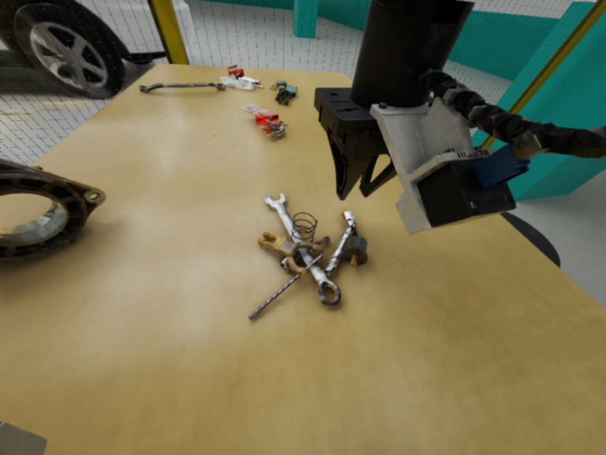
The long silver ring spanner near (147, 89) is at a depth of 50.1cm.
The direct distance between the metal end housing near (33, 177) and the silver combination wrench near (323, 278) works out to 27.8cm.
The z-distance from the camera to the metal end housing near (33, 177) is 17.2cm.
